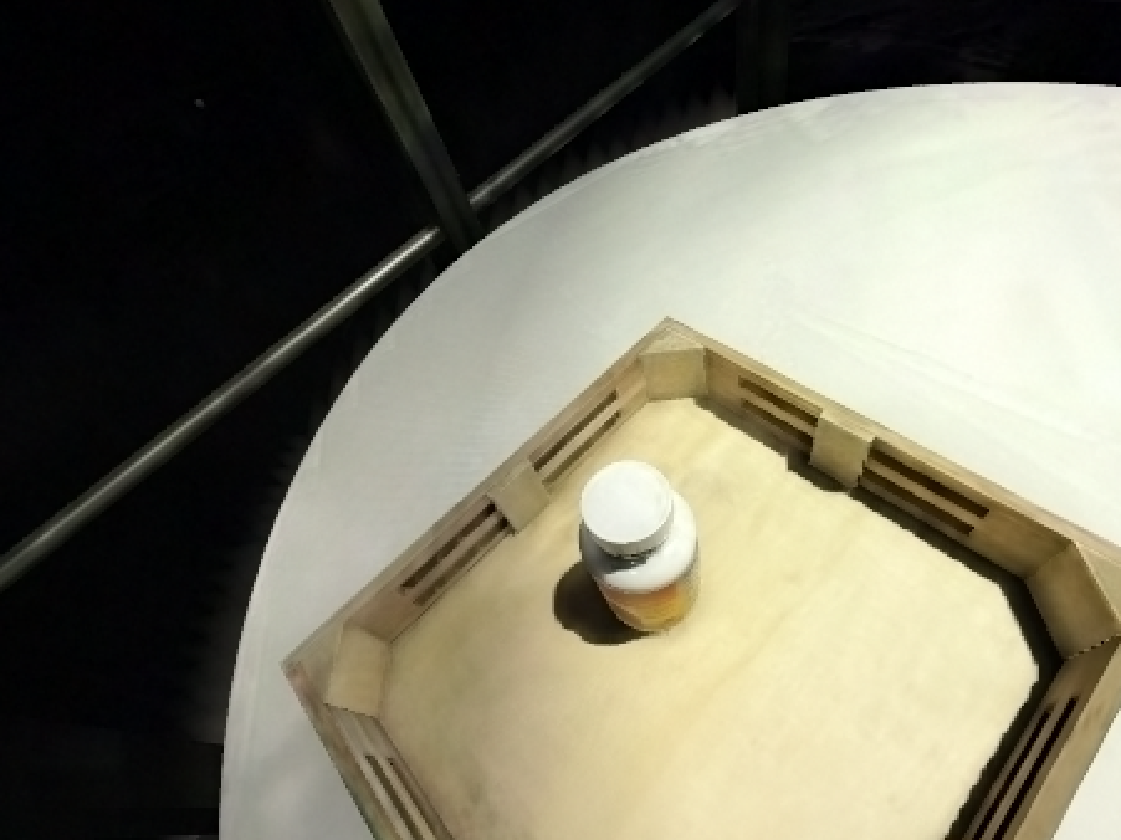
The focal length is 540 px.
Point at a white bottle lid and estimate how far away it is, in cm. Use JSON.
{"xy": [627, 515], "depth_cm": 22.4}
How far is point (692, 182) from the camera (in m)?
0.533
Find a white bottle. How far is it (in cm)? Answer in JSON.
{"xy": [647, 600], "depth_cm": 25.0}
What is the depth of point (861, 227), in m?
0.451
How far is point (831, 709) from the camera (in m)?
0.261
